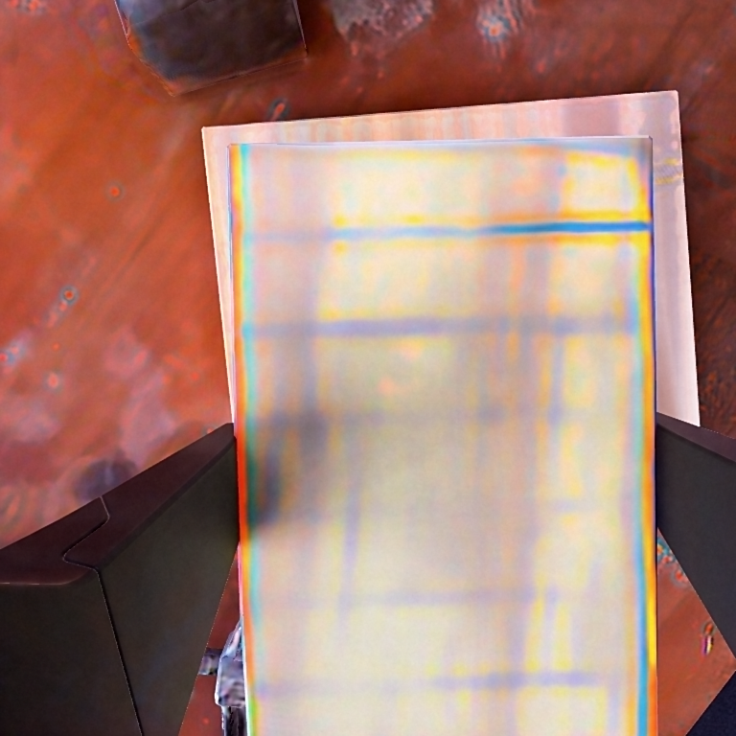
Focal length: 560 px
Out of the spot at column 543, row 330 and the spot at column 626, row 113, closest to the camera is the spot at column 543, row 330.
Out of the spot at column 496, row 87 and the spot at column 318, row 381, closest to the camera is the spot at column 318, row 381.
Between the spot at column 527, row 280 and the spot at column 206, row 305, the nearer to the camera turns out to be the spot at column 527, row 280.
The distance from the camera to the spot at column 118, row 366 is 18.0 centimeters.
Measured in 3D, the distance from the spot at column 496, row 87 to the spot at column 527, row 280 is 10.9 centimeters.
The spot at column 543, row 330 and the spot at column 626, row 113 are 9.8 centimeters apart.
A string stretched from the spot at column 206, row 305 to the spot at column 118, row 366 would measure 3.5 centimeters.
